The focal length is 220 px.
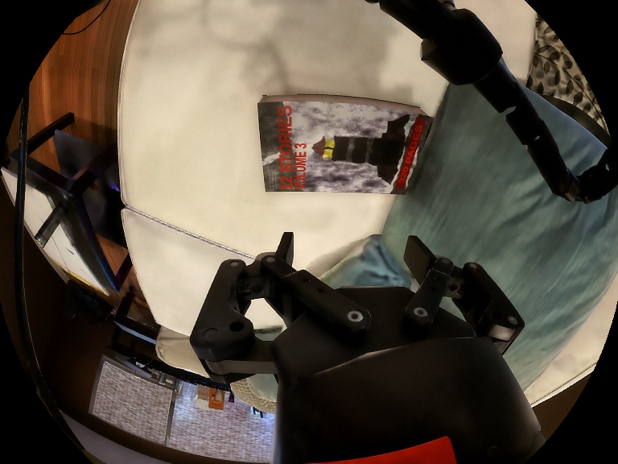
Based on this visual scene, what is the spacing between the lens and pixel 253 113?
0.668 feet

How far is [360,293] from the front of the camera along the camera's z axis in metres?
0.091

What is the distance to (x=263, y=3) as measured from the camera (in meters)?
0.117

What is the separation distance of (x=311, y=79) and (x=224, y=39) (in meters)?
0.098

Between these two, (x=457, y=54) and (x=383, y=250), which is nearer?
(x=457, y=54)

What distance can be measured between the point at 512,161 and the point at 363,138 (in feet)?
0.502

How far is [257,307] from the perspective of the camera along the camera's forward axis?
569 mm

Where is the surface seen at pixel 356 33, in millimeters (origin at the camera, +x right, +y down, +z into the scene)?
(45, -186, 141)

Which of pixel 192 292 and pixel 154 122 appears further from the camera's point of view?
pixel 192 292

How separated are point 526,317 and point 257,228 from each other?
1.285 ft

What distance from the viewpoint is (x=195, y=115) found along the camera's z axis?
0.198 meters

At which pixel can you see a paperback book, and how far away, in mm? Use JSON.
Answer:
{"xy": [369, 130], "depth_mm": 193}

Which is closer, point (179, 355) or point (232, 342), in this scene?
point (232, 342)

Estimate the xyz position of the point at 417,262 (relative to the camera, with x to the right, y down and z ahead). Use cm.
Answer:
(7.3, 2.0, 13.4)

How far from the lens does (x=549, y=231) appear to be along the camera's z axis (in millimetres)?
115

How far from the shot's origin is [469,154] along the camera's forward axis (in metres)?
0.163

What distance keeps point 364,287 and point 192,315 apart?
753 millimetres

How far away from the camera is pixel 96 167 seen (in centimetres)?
46.9
